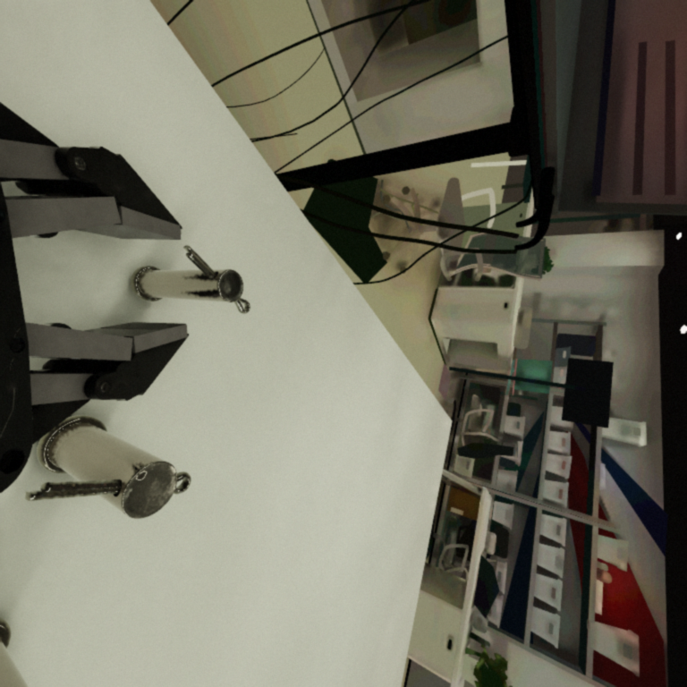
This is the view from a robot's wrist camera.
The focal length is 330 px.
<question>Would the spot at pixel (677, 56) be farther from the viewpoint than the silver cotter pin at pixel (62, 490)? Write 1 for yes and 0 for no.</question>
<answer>1</answer>
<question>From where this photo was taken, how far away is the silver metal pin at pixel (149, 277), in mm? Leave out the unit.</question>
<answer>157</answer>
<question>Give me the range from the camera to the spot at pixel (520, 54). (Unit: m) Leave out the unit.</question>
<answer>0.183</answer>
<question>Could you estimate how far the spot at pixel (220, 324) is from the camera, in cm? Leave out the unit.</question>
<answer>21.1</answer>
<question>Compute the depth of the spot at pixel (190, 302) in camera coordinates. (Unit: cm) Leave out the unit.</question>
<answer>19.1</answer>
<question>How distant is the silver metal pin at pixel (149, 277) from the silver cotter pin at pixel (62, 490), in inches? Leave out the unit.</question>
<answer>3.8</answer>
